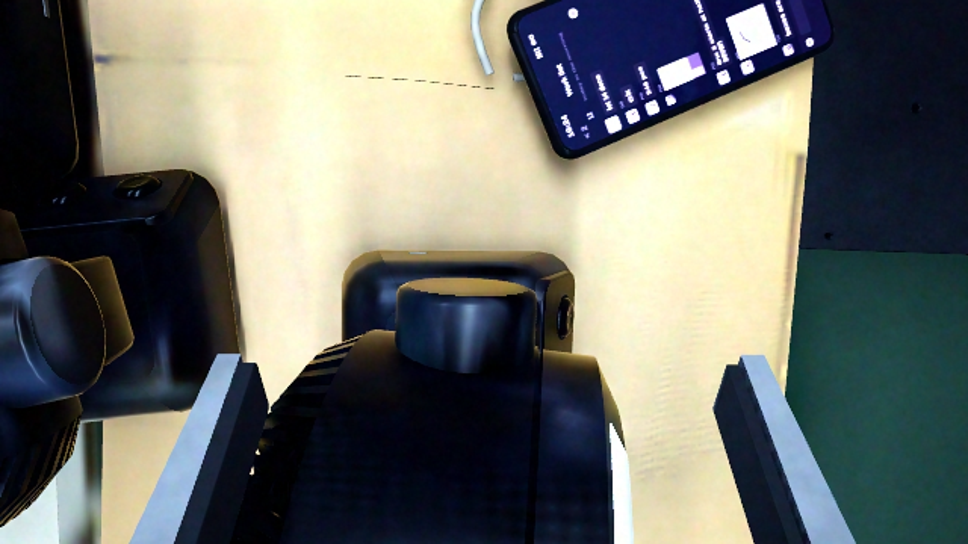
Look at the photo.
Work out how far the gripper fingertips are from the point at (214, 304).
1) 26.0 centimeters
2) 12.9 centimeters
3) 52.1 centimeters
1
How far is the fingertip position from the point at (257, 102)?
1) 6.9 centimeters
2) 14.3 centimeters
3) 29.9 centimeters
3
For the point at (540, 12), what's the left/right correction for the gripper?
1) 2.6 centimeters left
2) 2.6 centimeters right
2
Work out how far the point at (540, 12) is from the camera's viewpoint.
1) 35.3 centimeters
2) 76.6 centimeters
1
